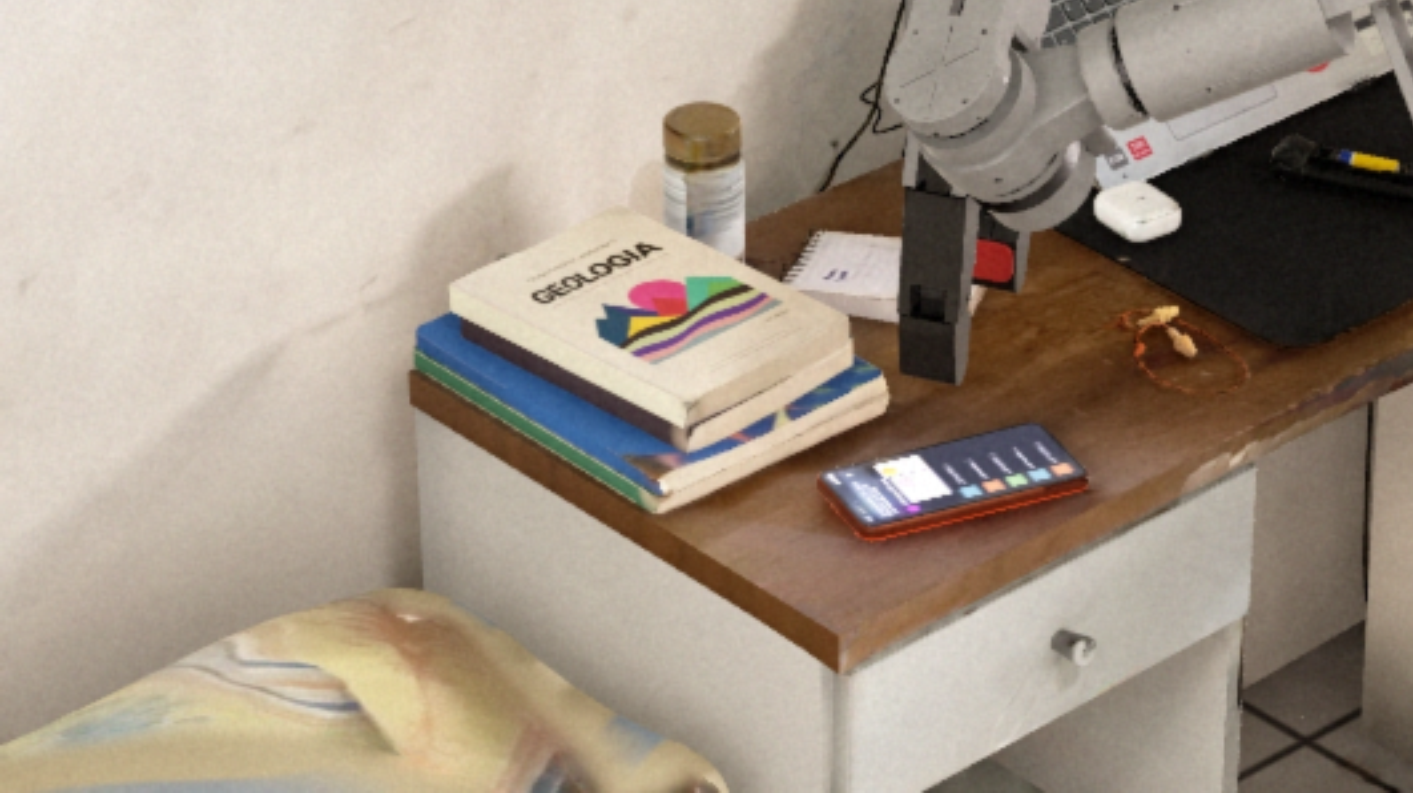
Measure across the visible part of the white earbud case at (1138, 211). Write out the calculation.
Real span ~ 5.9 cm
Opposite edges: (1104, 189), (1170, 233)
Span in pixels = sqrt((1170 - 1104)**2 + (233 - 189)**2) = 79 px
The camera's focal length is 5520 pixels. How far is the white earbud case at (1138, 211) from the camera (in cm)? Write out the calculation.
Distance from the camera = focal length * real span / span in pixels = 5520 * 5.9 / 79 = 412.3 cm
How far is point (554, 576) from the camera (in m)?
3.73
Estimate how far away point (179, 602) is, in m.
3.79
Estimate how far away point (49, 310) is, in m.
3.61
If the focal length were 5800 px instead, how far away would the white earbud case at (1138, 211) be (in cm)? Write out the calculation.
Distance from the camera = focal length * real span / span in pixels = 5800 * 5.9 / 79 = 433.2 cm
